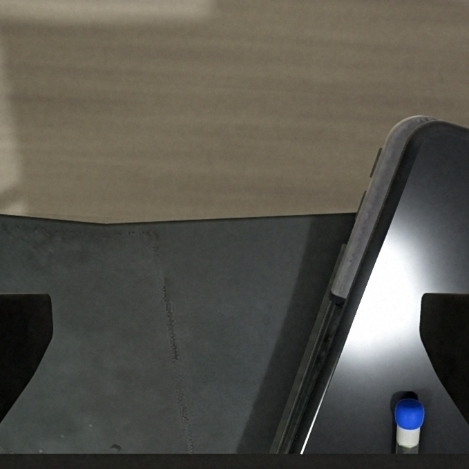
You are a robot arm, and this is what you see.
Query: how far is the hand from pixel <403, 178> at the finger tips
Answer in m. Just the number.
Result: 0.12
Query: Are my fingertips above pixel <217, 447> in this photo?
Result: yes
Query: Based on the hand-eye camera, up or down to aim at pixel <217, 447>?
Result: down
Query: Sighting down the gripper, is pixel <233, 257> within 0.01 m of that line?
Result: no
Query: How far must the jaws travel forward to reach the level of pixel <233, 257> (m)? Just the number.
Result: 0.14
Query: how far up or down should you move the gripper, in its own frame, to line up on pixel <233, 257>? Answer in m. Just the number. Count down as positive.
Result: 0.03
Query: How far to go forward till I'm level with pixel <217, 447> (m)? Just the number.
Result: 0.14
